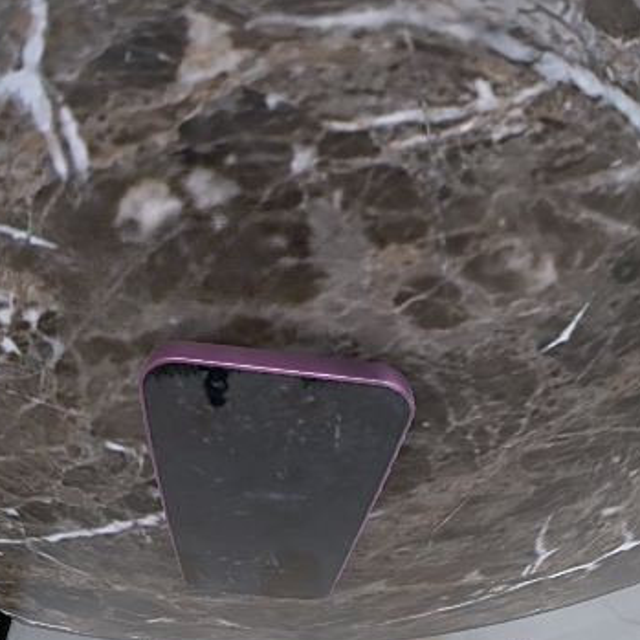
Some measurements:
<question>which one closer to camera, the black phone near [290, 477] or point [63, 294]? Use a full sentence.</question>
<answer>Checking the black phone near [290, 477] against point [63, 294], the one with less depth is point [63, 294].</answer>
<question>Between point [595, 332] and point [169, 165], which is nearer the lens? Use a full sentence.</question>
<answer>When point [169, 165] and point [595, 332] are compared by distance to the camera, the closer is point [169, 165].</answer>
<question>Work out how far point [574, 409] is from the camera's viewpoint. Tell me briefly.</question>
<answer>The distance from the camera to point [574, 409] is 0.125 metres.</answer>
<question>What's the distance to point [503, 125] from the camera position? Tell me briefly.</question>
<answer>In camera coordinates, point [503, 125] has a depth of 0.080 metres.</answer>
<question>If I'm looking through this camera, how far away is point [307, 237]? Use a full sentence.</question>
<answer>Seen from the camera, point [307, 237] lies at a depth of 0.094 metres.</answer>
